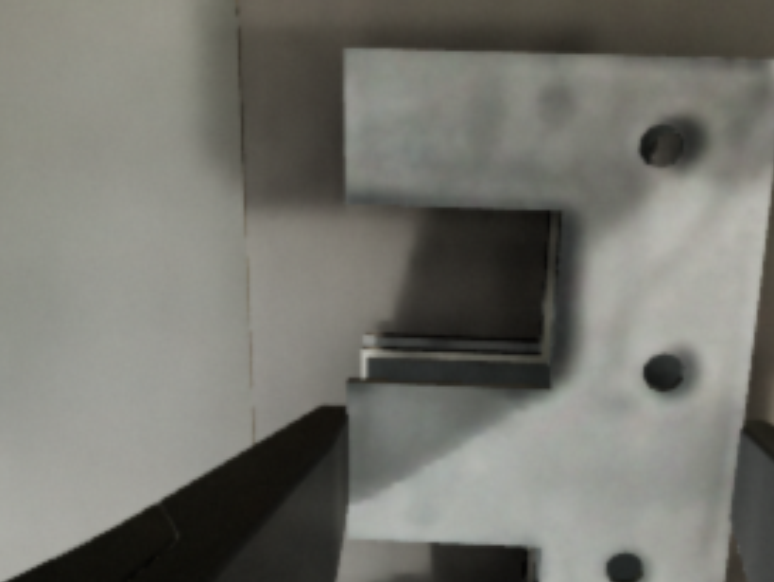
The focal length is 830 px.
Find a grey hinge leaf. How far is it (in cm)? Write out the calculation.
Position in the image: (452, 140)
Endpoints: (349, 422), (739, 432)
Apparent size = sqrt((739 - 349)^2 + (432 - 422)^2) = 390 px
Actual size ≈ 4.8 cm
Depth = focal length * actual size / apparent size = 830 * 4.8 / 390 = 10.2 cm
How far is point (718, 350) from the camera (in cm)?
9.9
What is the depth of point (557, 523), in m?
0.105
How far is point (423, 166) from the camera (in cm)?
9.5
